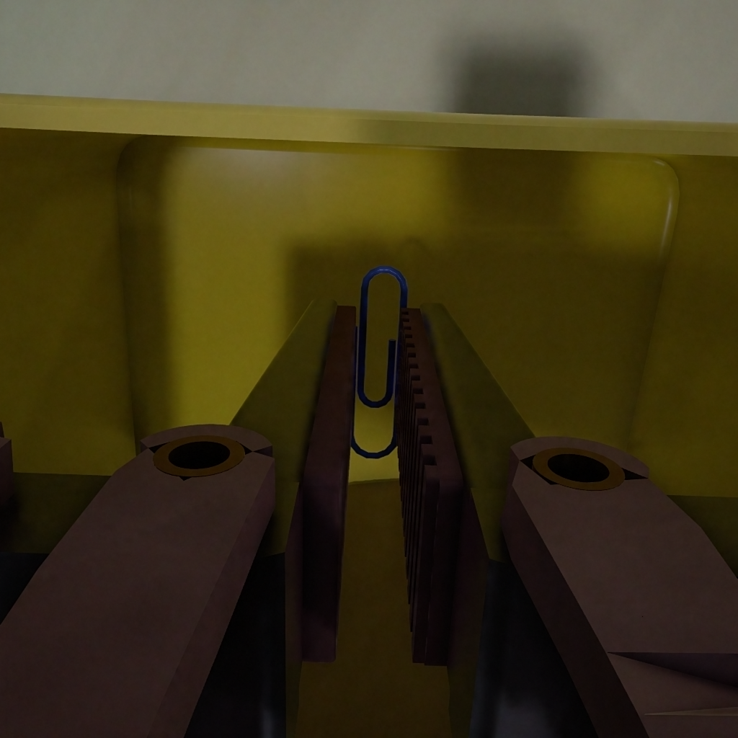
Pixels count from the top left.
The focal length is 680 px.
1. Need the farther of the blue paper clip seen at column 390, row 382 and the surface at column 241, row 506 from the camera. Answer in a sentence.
Of the blue paper clip seen at column 390, row 382 and the surface at column 241, row 506, the one farther from the camera is the blue paper clip seen at column 390, row 382.
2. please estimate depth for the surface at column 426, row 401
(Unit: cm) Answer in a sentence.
The range from the camera to the surface at column 426, row 401 is 7.1 cm.
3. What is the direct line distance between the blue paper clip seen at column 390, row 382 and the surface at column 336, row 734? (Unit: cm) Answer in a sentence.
The straight-line distance between the blue paper clip seen at column 390, row 382 and the surface at column 336, row 734 is 5.3 cm.
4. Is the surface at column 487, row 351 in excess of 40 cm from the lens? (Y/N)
N
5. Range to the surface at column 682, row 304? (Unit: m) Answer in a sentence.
The depth of the surface at column 682, row 304 is 0.140 m.
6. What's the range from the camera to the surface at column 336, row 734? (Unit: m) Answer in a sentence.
The range from the camera to the surface at column 336, row 734 is 0.098 m.
